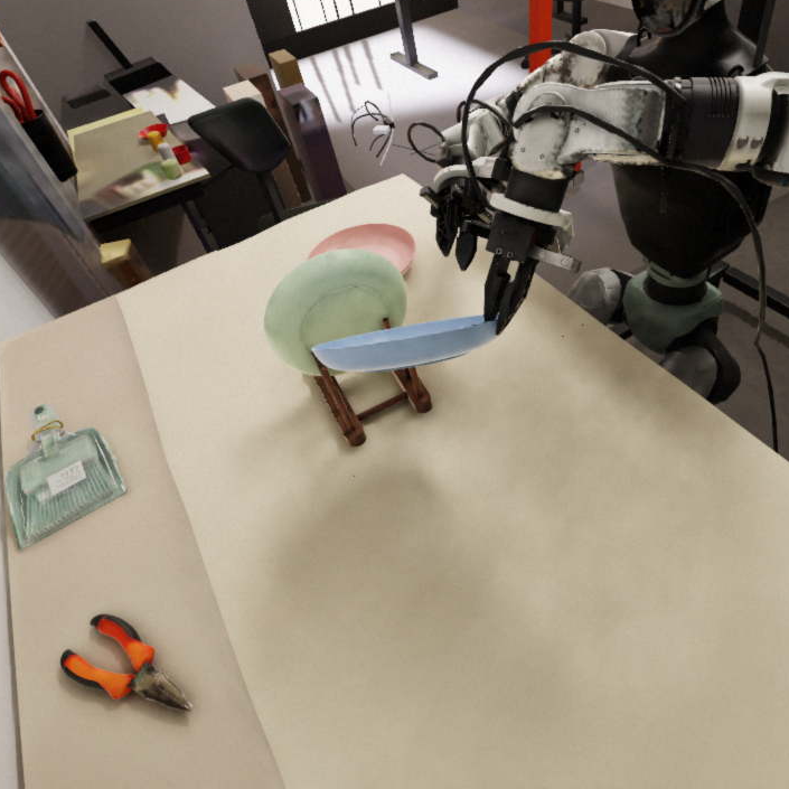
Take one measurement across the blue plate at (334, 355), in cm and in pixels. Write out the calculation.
Actual size ~ 15.8 cm
Edges: (321, 362), (495, 331)
Size in the image = sqrt((495 - 321)**2 + (362 - 331)**2) = 177 px
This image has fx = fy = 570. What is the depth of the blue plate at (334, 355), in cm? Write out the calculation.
Distance from the camera = focal length * actual size / size in the image = 570 * 15.8 / 177 = 50.9 cm
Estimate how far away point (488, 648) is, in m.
0.54
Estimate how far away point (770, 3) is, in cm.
55.7
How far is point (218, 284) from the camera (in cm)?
101.6
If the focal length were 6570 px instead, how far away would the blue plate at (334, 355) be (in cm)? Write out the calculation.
Distance from the camera = focal length * actual size / size in the image = 6570 * 15.8 / 177 = 586.5 cm
